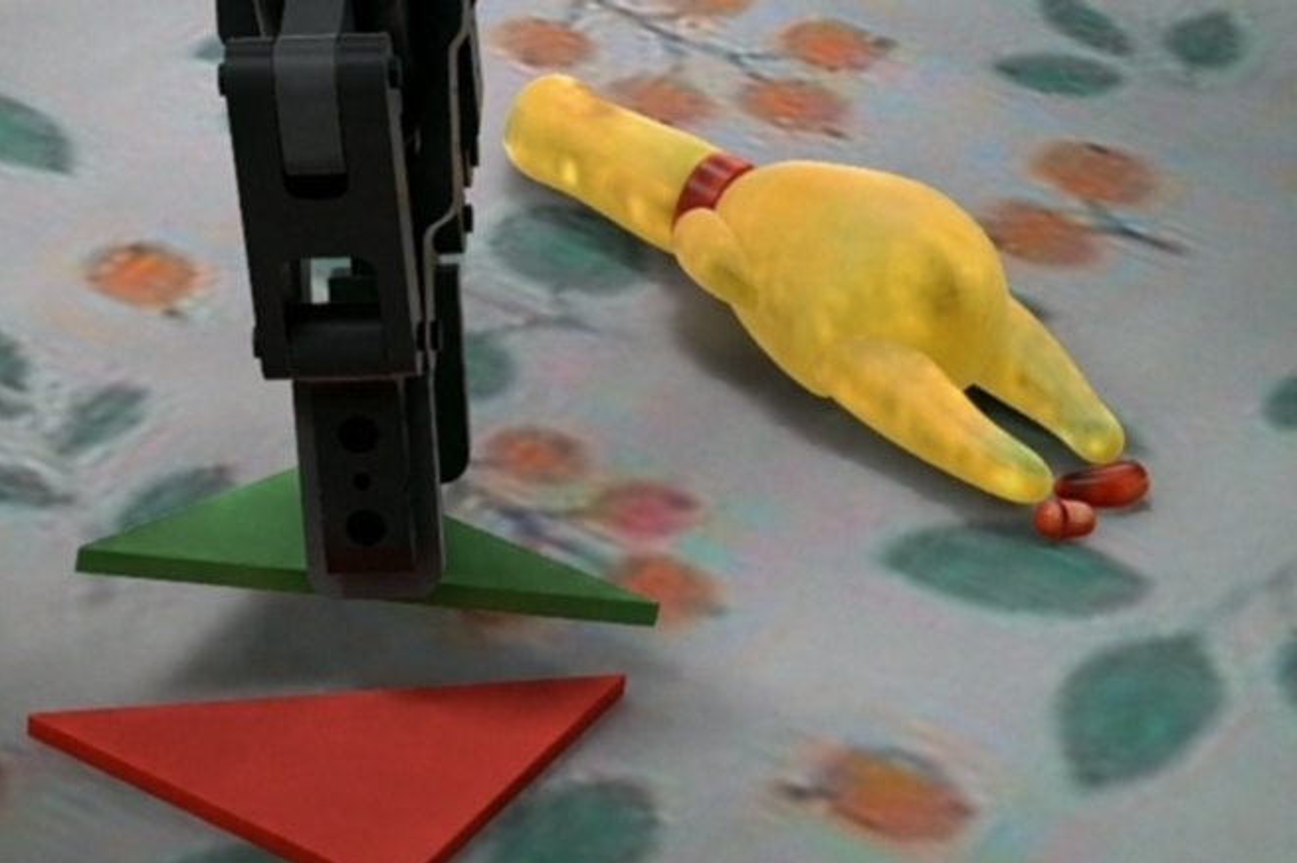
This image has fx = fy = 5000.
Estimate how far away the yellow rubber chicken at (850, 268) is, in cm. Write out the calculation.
Physical size ≈ 4.2 cm
Opposite edges: (778, 364), (916, 182)
Size in pixels = sqrt((916 - 778)^2 + (364 - 182)^2) = 228 px
Depth = focal length * physical size / size in pixels = 5000 * 4.2 / 228 = 92.1 cm
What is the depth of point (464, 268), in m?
0.94
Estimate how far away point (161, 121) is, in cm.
97.1
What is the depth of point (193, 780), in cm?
80.0
